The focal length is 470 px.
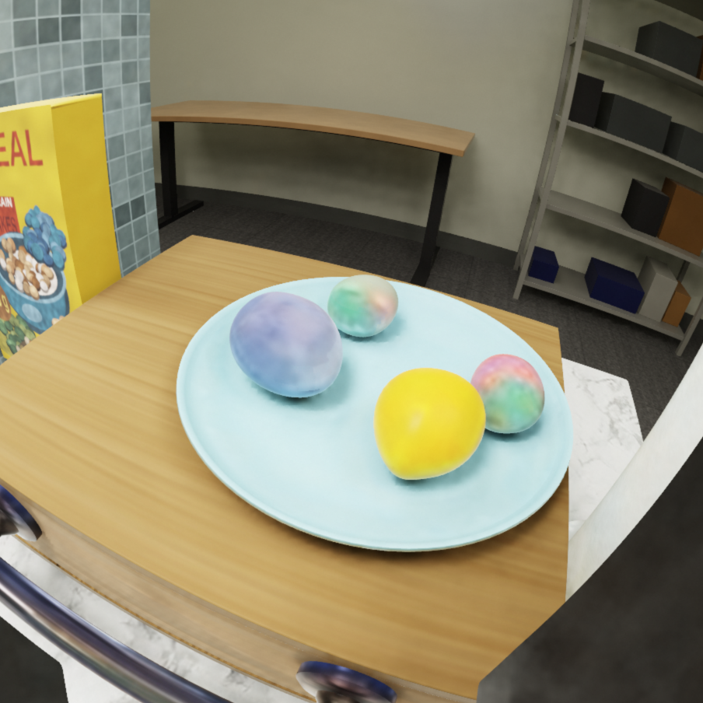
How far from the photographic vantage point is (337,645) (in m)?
0.167

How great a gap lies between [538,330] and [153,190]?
601mm

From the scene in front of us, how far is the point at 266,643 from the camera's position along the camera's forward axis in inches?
7.30

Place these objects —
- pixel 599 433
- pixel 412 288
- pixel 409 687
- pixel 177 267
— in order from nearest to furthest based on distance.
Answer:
pixel 409 687, pixel 412 288, pixel 177 267, pixel 599 433

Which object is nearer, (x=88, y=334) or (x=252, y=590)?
(x=252, y=590)

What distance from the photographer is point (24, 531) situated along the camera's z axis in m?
0.219

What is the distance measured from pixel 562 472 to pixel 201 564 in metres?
0.193

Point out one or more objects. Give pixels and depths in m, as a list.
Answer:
- yellow fruit [428,403]: 0.217 m
- yellow cereal box [8,191]: 0.315 m

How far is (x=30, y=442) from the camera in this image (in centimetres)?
22.9

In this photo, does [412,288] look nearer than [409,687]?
No

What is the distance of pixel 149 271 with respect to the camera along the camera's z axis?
0.413 metres

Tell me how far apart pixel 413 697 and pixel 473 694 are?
0.033 m

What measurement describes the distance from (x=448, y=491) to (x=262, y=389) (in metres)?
0.129

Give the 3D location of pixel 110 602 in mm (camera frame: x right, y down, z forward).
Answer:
(-167, 172, 259)

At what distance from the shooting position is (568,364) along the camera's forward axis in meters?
0.584

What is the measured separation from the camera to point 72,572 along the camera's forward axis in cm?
25.9

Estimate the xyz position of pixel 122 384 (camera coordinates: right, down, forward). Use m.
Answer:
(-0.151, 0.020, 0.281)

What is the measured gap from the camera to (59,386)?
27.2 cm
